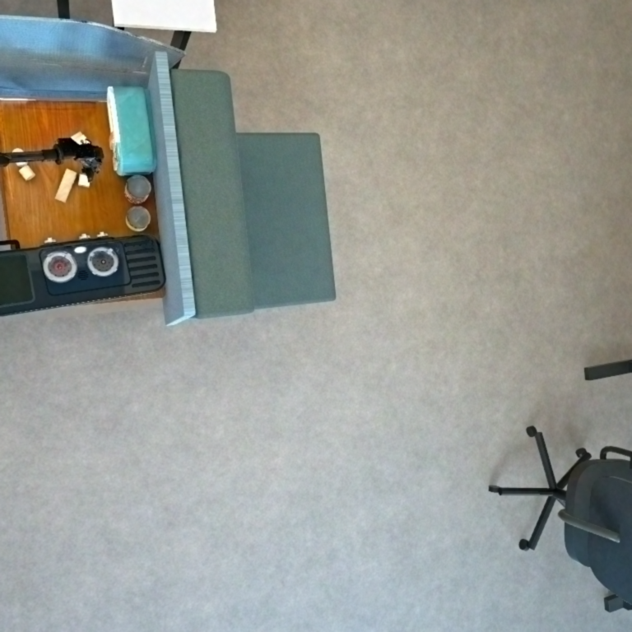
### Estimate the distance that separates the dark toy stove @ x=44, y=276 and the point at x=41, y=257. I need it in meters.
0.05

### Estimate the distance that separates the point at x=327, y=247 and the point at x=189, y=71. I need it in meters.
0.91

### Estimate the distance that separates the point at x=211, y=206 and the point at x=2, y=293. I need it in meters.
0.64

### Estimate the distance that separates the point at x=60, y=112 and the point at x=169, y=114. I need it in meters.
0.42

